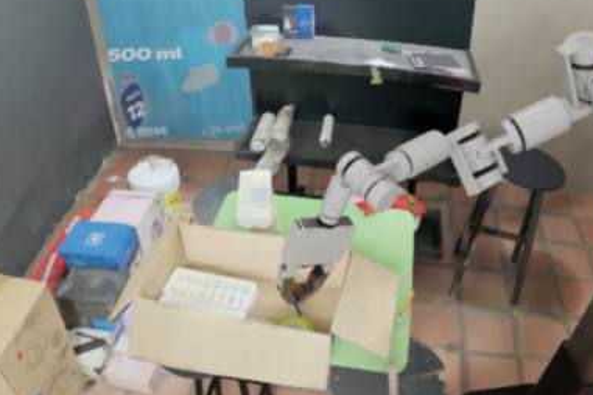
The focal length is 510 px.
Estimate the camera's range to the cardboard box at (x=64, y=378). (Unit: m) 1.91 m
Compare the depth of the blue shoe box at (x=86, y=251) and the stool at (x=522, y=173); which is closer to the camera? the stool
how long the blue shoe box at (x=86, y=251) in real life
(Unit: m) 0.35 m
